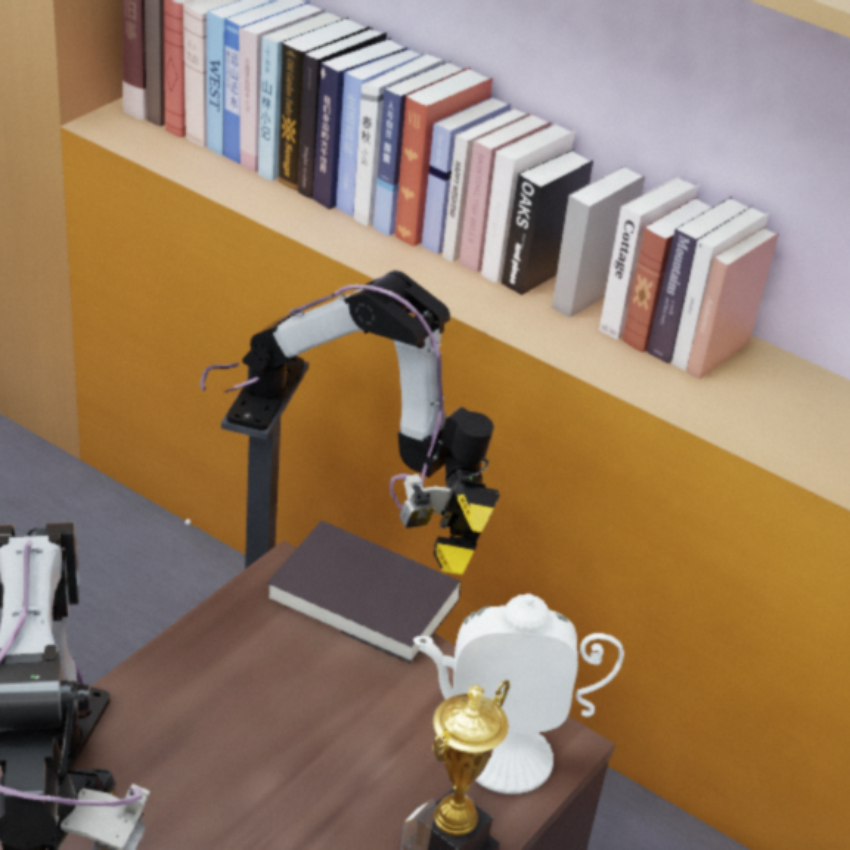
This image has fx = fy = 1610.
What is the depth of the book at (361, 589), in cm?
237.1
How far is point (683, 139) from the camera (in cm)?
257.8
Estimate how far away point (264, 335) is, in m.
2.59
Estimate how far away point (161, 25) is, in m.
2.86
